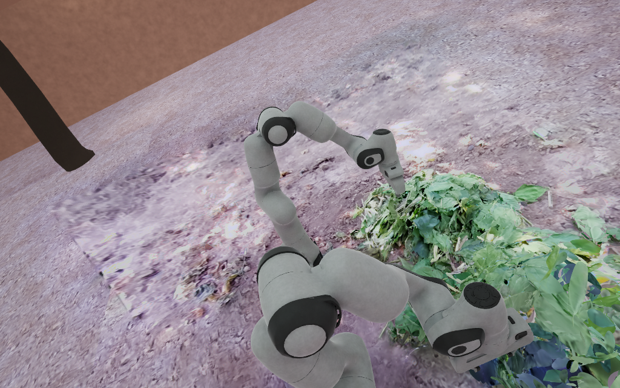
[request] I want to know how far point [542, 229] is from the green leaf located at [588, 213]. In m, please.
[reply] 0.17 m
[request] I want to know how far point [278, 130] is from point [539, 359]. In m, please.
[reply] 0.99 m
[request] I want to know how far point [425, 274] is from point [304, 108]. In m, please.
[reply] 0.76 m
